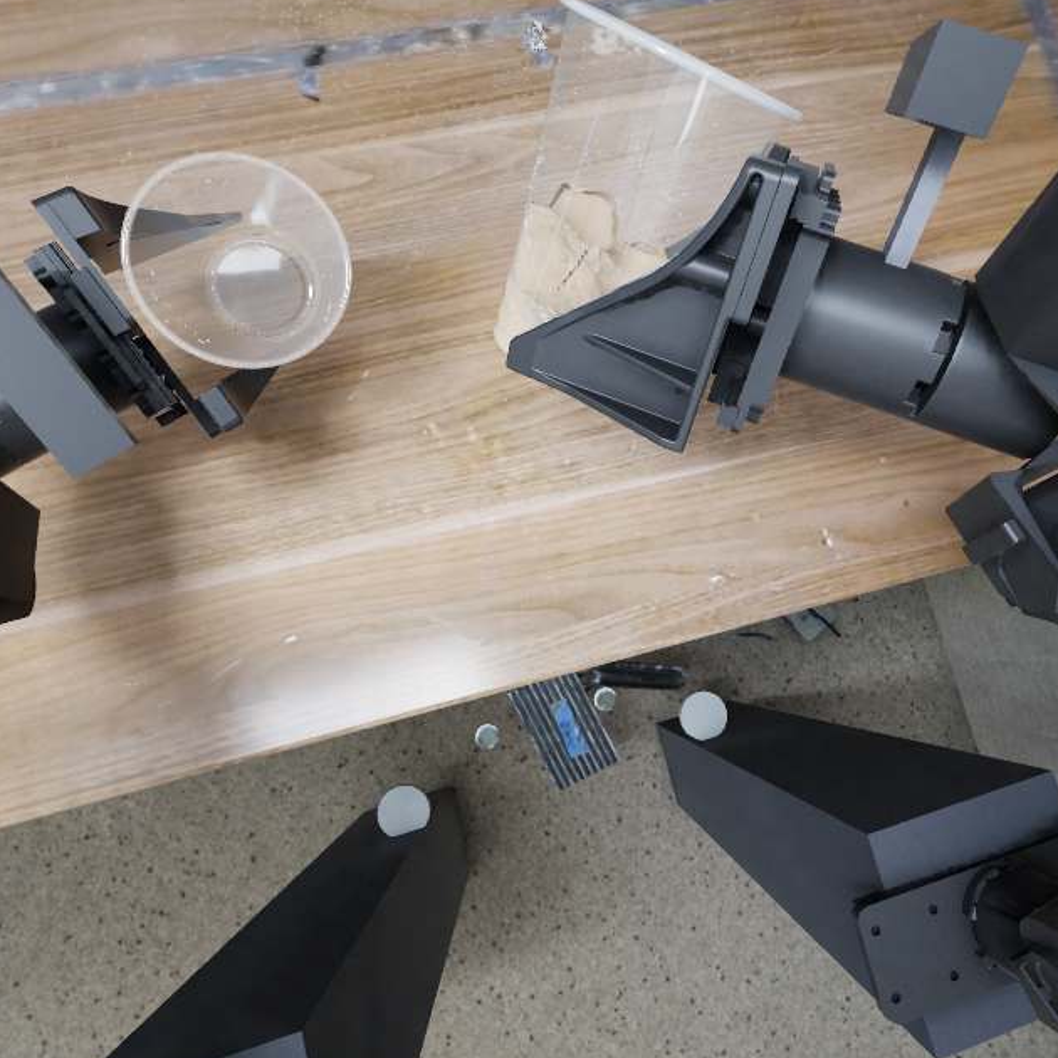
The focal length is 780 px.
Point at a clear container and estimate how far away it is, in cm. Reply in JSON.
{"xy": [282, 291], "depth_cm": 46.9}
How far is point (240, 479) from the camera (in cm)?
49.6
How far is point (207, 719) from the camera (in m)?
0.467
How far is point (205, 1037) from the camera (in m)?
0.477
